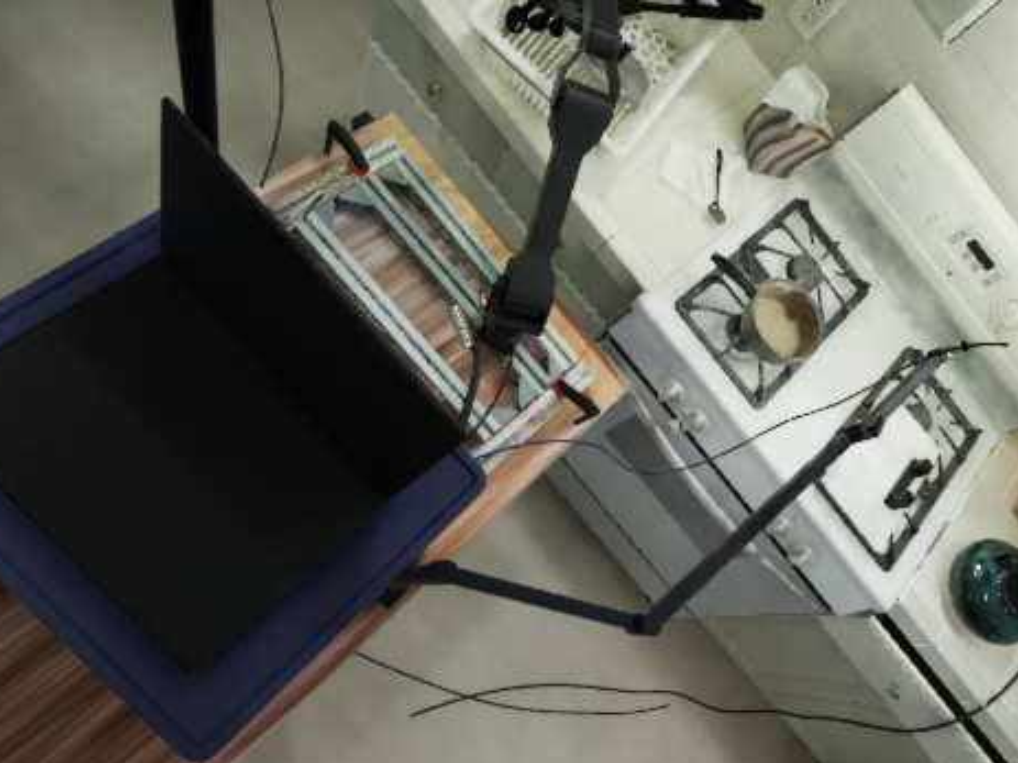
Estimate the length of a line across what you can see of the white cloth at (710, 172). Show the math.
Actual size ≈ 18.0 cm
Edges: (672, 141), (742, 199)
Size in pixels = √((742 − 672)² + (199 − 141)²) = 91 px
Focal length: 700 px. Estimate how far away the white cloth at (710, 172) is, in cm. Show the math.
Depth = focal length × actual size ÷ size in pixels = 700 × 18.0 ÷ 91 = 138.5 cm
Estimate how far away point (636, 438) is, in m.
1.52
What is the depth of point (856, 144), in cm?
135.3
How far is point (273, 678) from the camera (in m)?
0.77
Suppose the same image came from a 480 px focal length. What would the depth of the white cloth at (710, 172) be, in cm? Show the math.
Depth = focal length × actual size ÷ size in pixels = 480 × 18.0 ÷ 91 = 94.9 cm
